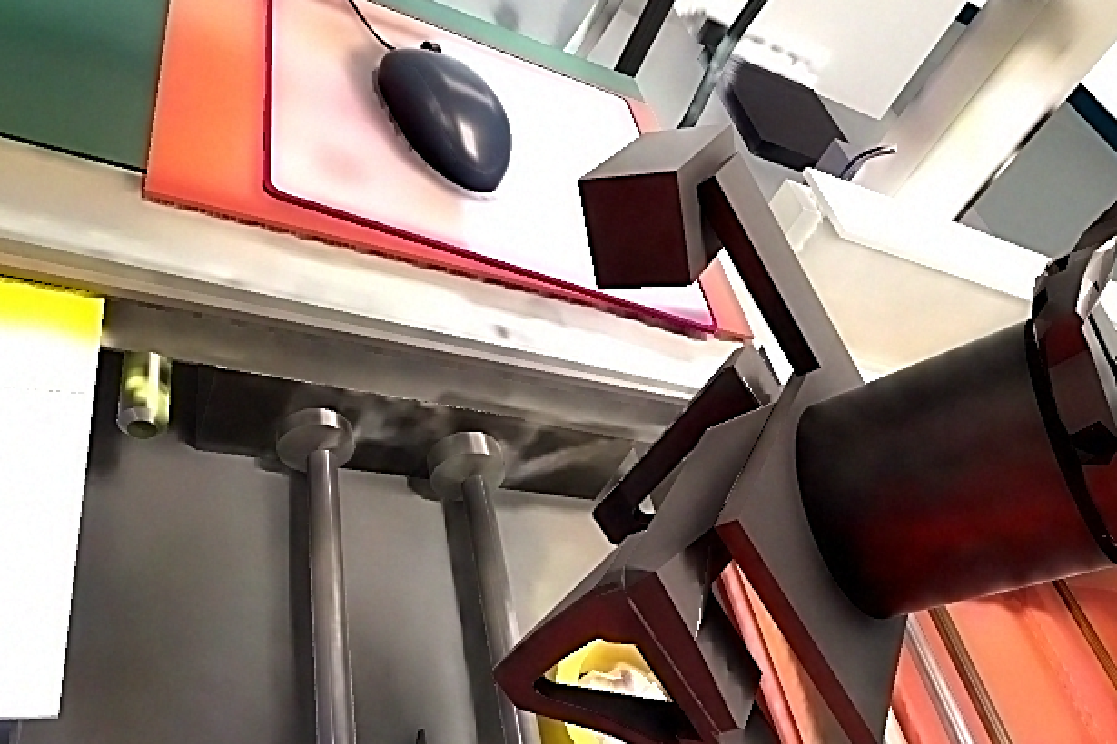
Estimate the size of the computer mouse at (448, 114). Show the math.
Physical size ≈ 10.0 cm
Endpoints: (387, 52), (506, 172)
Size in pixels = sqrt((506 - 387)^2 + (172 - 52)^2) = 169 px
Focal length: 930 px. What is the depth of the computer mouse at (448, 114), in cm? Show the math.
Depth = focal length * physical size / size in pixels = 930 * 10.0 / 169 = 55.0 cm
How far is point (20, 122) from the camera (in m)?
0.399
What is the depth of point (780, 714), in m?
0.642
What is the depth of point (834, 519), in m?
0.210
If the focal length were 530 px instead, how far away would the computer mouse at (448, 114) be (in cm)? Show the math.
Depth = focal length * physical size / size in pixels = 530 * 10.0 / 169 = 31.4 cm
